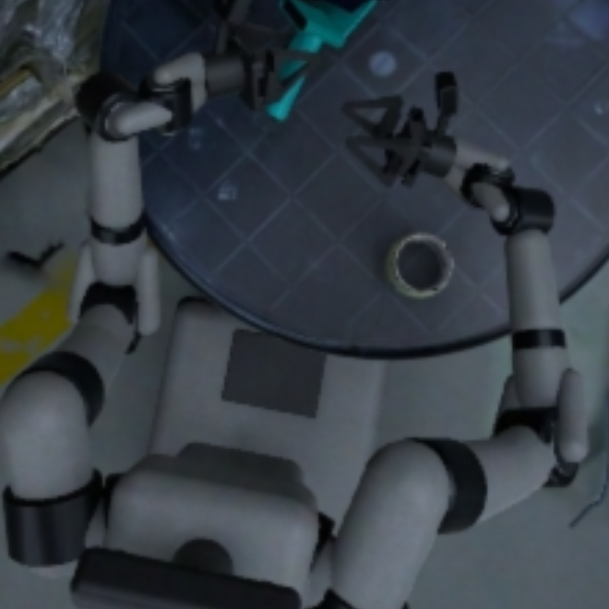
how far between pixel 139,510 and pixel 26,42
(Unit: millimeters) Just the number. 971
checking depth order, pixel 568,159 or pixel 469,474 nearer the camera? pixel 469,474
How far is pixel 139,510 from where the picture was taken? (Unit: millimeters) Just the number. 884
